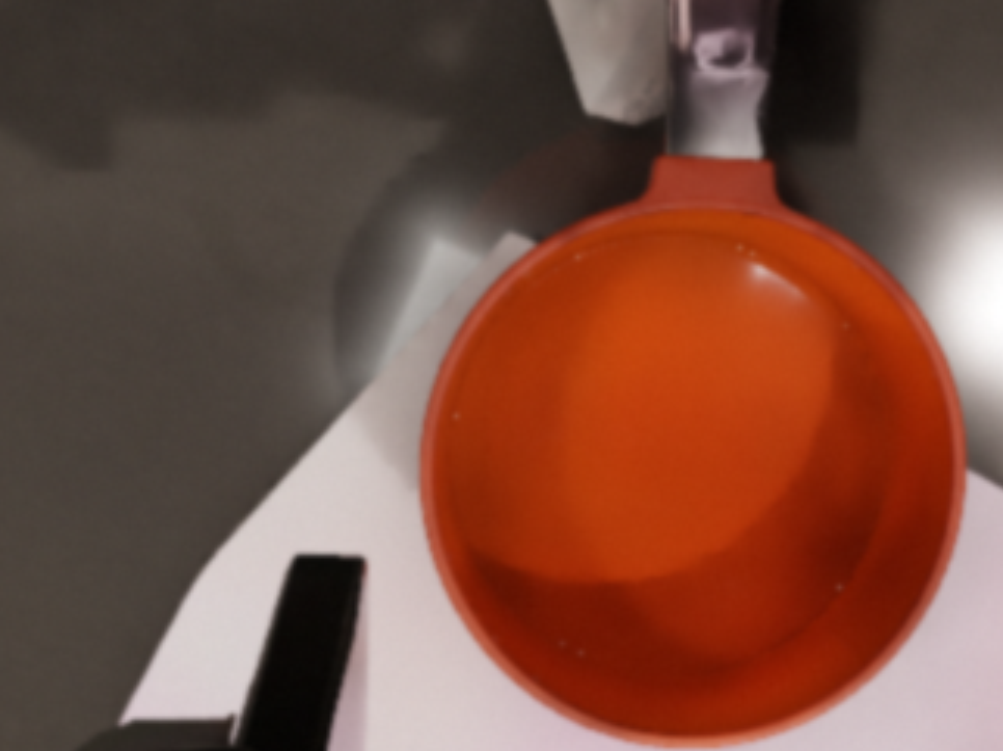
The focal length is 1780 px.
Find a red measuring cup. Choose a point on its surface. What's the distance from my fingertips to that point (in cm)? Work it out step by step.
Where the fingertips would meet: at (820, 614), depth: about 17.2 cm
Red measuring cup: at (724, 425), depth: about 26.5 cm
Ahead = object depth - fingertip depth = 26.5 - 17.2 = 9.3 cm
Right of the fingertips: about 0.2 cm
Down from the fingertips: about -2.0 cm
Total distance = sqrt(ahead^2 + right^2 + down^2) = sqrt(9.3^2 + 0.2^2 + (-2.0)^2) = 9.5 cm
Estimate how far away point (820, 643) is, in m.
0.26
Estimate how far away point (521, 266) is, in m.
0.23
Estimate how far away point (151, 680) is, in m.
0.29
